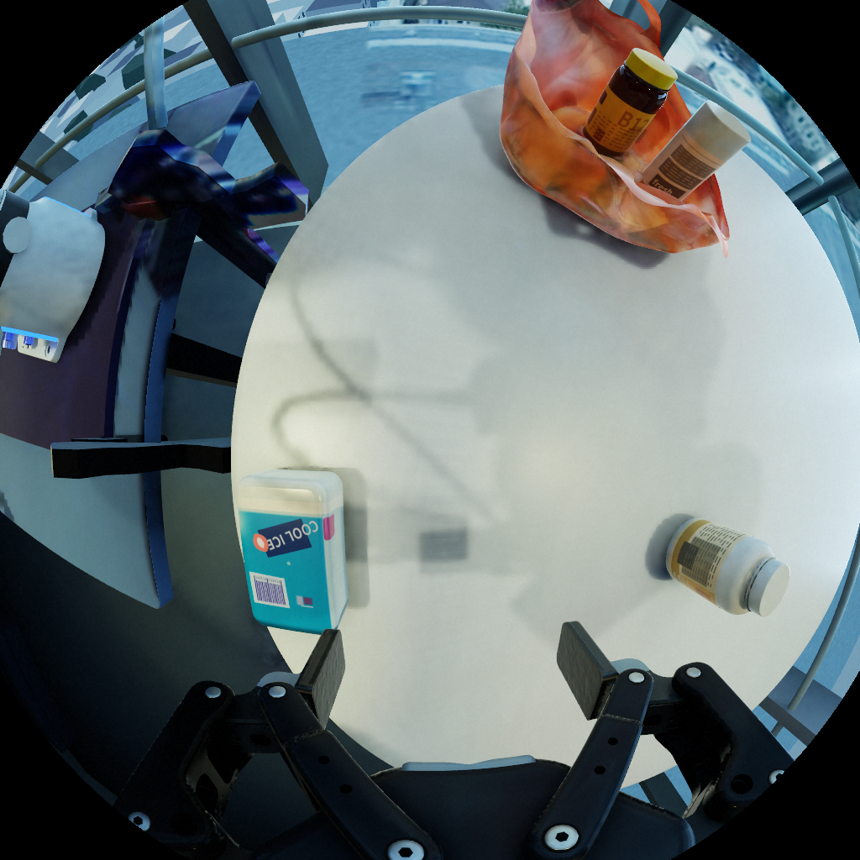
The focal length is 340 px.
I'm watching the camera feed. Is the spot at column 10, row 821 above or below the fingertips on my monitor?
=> below
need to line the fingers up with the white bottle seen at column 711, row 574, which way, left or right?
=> right
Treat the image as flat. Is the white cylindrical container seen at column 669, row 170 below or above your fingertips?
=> above
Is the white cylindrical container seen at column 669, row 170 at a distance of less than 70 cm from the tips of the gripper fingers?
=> yes
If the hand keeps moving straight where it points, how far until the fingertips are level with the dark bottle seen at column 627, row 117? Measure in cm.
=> 3.4
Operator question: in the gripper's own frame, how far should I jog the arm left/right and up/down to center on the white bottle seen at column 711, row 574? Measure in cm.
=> right: 17.8, down: 1.2
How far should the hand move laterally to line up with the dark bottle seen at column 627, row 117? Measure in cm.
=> right: 14.9
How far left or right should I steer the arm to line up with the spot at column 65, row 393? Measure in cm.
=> left: 38.2
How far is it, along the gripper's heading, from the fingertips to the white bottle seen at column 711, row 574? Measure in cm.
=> 3.3
